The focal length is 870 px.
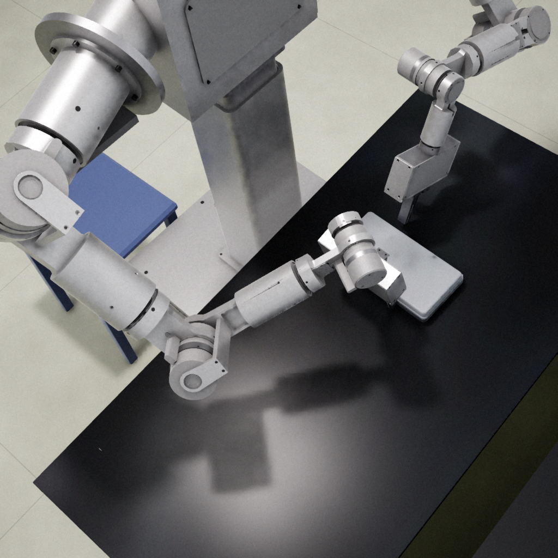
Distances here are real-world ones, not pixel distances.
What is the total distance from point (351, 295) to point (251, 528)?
49.7cm

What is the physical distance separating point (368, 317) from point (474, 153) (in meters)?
0.461

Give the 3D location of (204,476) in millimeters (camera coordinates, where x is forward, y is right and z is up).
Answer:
(1588, -136, -360)

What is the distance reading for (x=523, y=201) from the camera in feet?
5.956

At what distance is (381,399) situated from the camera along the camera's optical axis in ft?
5.336

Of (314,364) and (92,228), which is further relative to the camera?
(92,228)

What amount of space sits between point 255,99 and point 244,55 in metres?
0.134

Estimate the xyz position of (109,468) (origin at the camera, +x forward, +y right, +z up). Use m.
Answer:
(1.616, -0.315, -0.351)

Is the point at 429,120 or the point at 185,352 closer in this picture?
the point at 185,352

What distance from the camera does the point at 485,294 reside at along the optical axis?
171.4 centimetres

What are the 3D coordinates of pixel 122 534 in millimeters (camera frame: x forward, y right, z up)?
(1550, -278, -454)

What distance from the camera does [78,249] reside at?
135.2 cm

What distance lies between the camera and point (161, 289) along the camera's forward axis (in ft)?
7.093

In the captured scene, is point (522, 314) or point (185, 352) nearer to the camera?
point (185, 352)

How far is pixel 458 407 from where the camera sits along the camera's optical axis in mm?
1602

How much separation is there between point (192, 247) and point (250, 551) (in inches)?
35.92

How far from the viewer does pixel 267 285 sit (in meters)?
1.447

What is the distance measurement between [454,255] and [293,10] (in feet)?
1.930

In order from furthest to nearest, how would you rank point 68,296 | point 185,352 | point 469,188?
1. point 68,296
2. point 469,188
3. point 185,352

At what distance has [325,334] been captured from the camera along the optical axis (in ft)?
5.603

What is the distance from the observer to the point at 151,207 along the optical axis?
7.351ft

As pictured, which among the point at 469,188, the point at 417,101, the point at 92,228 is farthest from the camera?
the point at 92,228

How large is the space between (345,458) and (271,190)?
23.50 inches
